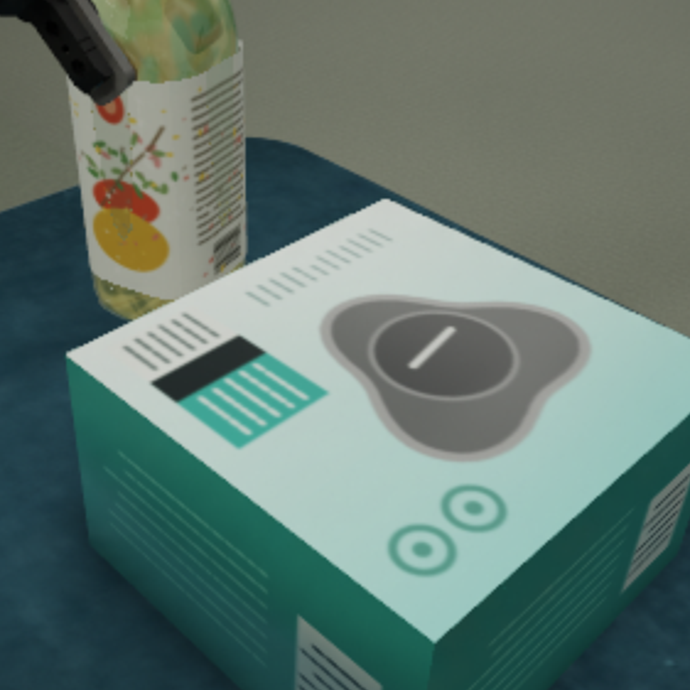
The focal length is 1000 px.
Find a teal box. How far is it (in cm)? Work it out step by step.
Location: (345, 386)
Opposite edges: (85, 343), (635, 597)
Size in pixels = √((635 − 85)² + (597 − 343)²) = 606 px
True size ≈ 21.3 cm
Distance from the camera = focal length × true size ÷ size in pixels = 1000 × 21.3 ÷ 606 = 35.1 cm
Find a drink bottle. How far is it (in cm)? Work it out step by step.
Location: (185, 151)
Opposite edges: (73, 138), (245, 130)
Size in pixels = √((245 − 73)² + (138 − 130)²) = 172 px
True size ≈ 6.9 cm
Distance from the camera = focal length × true size ÷ size in pixels = 1000 × 6.9 ÷ 172 = 40.1 cm
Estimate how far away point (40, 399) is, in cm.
47.2
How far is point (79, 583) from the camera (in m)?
0.382
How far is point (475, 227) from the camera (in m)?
2.054
